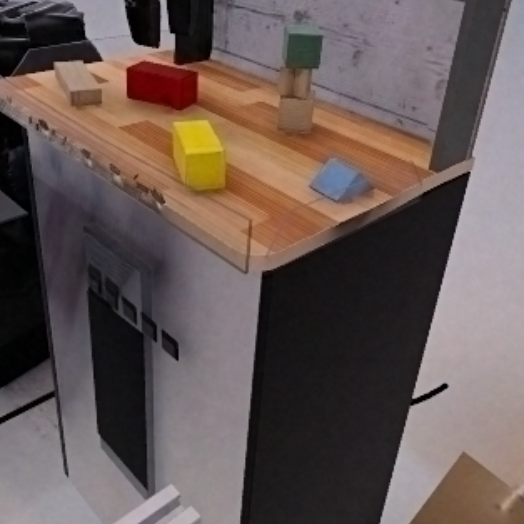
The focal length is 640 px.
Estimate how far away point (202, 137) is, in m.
0.455
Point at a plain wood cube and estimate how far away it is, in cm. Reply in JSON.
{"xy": [297, 114], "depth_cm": 54.2}
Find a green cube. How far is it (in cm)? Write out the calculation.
Position in the image: (302, 40)
Edge pixels: (302, 25), (302, 68)
Size in pixels = 68 - 25 = 43 px
Real size: about 3.6 cm
Depth = focal length * real size / size in pixels = 640 * 3.6 / 43 = 53.6 cm
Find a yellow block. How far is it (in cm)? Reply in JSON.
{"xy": [202, 174], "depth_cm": 44.0}
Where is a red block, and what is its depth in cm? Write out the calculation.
Position in the image: (172, 89)
Edge pixels: (127, 78), (198, 93)
Size in pixels = sqrt((198 - 127)^2 + (93 - 78)^2) = 73 px
Real size: about 6.7 cm
Depth = focal length * real size / size in pixels = 640 * 6.7 / 73 = 58.7 cm
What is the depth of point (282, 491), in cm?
53.4
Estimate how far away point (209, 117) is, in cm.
57.2
